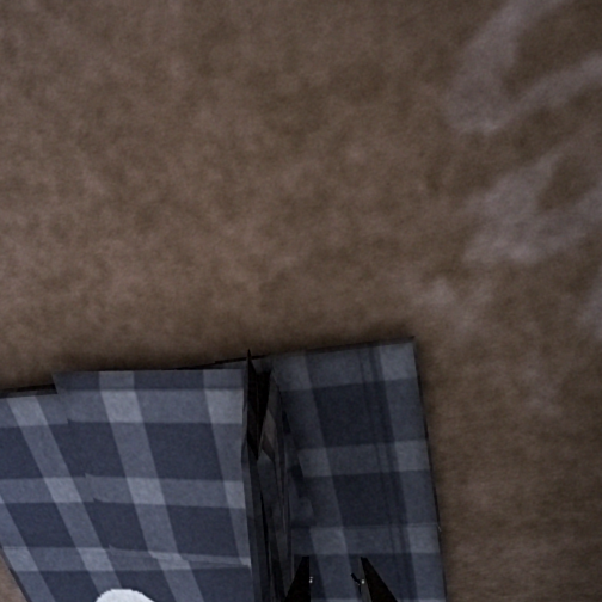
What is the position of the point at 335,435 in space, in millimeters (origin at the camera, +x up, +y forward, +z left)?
(-50, 166, -13)

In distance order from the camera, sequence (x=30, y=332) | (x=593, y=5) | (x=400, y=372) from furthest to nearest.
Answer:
(x=30, y=332) → (x=400, y=372) → (x=593, y=5)

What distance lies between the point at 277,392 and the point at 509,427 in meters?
0.084

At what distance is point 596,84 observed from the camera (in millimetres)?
120

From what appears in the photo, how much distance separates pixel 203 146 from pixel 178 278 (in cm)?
4.6

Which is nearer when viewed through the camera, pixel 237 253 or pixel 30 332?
pixel 237 253

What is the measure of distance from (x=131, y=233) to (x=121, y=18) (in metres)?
0.064

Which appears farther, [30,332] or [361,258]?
[30,332]

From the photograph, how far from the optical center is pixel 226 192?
0.145 m

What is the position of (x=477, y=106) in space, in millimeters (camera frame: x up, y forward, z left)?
(55, 126, -50)

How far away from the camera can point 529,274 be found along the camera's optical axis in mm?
141

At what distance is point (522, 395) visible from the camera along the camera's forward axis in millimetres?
156

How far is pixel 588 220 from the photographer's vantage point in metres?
0.133

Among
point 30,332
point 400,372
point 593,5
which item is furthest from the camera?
point 30,332

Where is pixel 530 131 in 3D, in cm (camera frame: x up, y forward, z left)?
(4.8, 12.7, -6.5)

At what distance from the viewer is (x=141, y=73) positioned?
0.136 meters

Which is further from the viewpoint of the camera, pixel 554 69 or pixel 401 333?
pixel 401 333

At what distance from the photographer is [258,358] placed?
15.6 centimetres

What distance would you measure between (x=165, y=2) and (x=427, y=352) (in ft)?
0.441

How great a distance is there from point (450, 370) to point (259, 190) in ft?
0.293

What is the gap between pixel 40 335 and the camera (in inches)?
6.91

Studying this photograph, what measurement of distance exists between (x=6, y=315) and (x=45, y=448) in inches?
2.19

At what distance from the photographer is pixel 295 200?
143 mm
